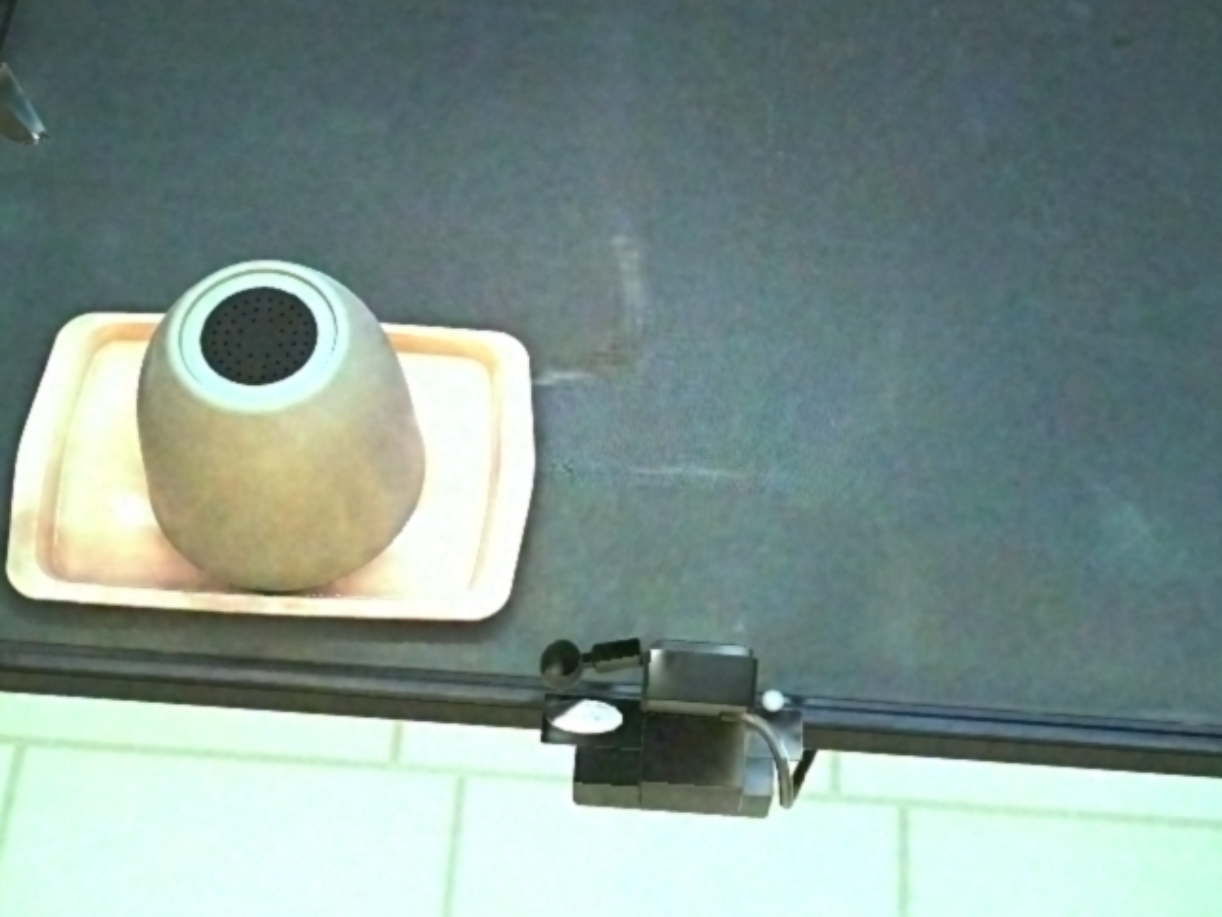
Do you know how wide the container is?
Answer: about 116 millimetres
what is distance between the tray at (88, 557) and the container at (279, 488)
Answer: about 121 millimetres
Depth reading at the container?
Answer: about 910 millimetres
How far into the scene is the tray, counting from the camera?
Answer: about 976 millimetres
